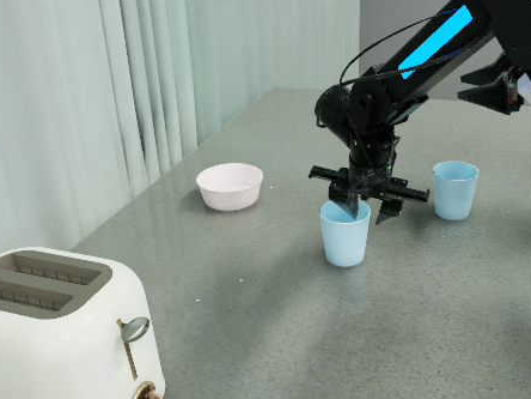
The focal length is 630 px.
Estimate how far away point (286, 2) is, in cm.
196.7
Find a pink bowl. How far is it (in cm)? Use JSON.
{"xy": [238, 193], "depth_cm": 111.5}
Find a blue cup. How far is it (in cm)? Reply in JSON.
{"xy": [446, 185], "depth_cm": 106.3}
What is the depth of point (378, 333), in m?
0.828
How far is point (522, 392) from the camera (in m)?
0.730
